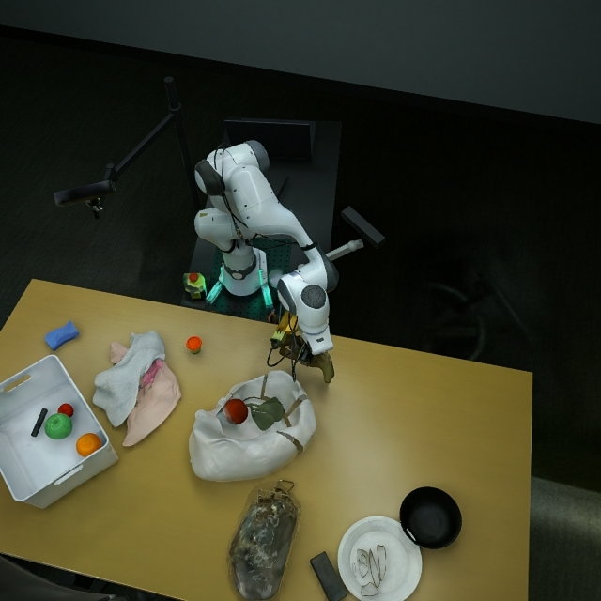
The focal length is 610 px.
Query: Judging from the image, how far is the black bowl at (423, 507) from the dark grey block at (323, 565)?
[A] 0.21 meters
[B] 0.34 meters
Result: [B] 0.34 meters
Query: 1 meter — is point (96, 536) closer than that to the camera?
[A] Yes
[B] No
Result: [B] No
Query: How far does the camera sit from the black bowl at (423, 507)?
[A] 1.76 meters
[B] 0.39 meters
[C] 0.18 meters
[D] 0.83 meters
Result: [A] 1.76 meters
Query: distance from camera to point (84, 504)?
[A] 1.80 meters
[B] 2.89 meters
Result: [A] 1.80 meters
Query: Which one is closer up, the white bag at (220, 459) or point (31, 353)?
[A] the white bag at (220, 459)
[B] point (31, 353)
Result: [A] the white bag at (220, 459)
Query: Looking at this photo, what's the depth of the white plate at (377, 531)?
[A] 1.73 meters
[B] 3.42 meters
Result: [A] 1.73 meters
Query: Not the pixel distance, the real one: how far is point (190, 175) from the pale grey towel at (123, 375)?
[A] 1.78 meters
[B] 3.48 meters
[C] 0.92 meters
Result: [C] 0.92 meters
